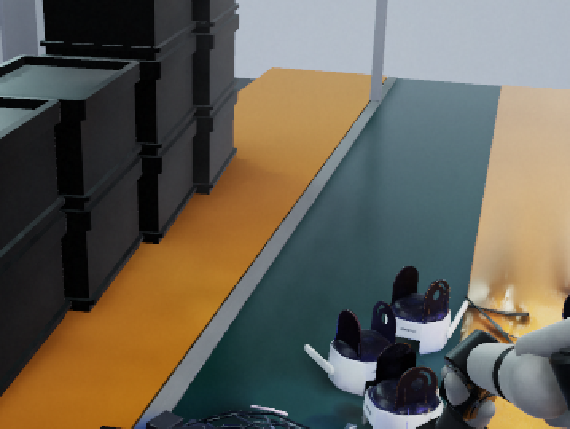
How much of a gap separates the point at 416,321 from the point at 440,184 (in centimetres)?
109.7

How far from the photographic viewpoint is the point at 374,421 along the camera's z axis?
1.519 metres

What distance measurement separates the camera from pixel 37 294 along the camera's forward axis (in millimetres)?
1764

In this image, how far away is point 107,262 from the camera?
2.047 metres

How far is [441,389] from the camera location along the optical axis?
119.6cm

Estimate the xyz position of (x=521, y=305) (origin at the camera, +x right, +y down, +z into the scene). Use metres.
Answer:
(0.504, 0.194, 2.048)

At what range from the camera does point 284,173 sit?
2.895 meters

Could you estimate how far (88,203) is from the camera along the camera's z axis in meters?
1.893

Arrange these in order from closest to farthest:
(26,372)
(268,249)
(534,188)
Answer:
1. (26,372)
2. (268,249)
3. (534,188)

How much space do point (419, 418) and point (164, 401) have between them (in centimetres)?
43.7

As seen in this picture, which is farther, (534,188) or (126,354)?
(534,188)

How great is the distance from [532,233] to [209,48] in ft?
3.160

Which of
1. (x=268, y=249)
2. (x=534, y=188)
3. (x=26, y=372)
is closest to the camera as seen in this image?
(x=26, y=372)

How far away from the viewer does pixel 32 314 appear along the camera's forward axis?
1746 millimetres

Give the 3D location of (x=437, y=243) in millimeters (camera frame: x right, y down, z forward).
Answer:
(378, 72, 2396)

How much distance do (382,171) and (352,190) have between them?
0.224 metres

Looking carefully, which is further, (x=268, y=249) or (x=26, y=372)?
(x=268, y=249)

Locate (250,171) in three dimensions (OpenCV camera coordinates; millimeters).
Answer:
(-103, -129, 2900)

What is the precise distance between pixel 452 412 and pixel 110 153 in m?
1.047

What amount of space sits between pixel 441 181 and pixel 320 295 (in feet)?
3.096

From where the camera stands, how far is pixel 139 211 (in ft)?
7.520

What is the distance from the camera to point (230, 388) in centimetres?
168.6
